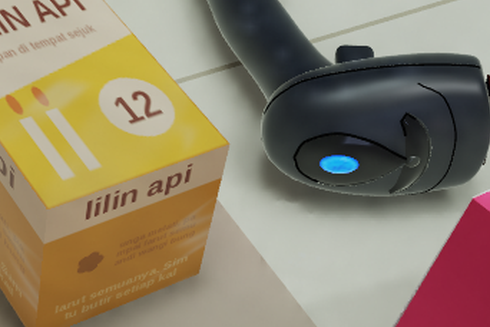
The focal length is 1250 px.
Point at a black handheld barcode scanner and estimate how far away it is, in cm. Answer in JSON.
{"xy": [410, 115], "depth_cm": 52.5}
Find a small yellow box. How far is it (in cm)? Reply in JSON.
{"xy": [52, 195], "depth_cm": 31.7}
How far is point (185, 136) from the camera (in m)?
0.34
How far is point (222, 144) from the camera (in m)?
0.34
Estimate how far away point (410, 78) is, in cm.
52.7
